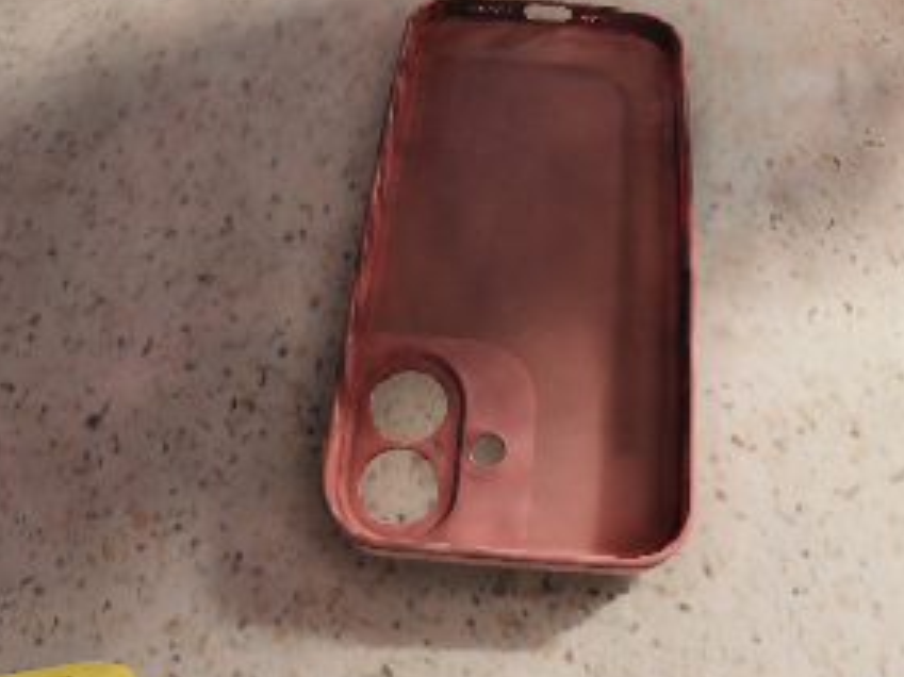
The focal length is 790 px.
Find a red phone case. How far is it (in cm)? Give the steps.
Pixel: (538, 282)
Endpoints: (354, 269), (695, 296)
Apparent span = sqrt((695 - 354)^2 + (296 - 269)^2) = 342 px
True span: about 7.7 cm
Depth = focal length * true span / apparent span = 790 * 7.7 / 342 = 17.8 cm
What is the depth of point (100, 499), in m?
0.157
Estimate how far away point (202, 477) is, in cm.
16.0
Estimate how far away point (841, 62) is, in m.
0.205
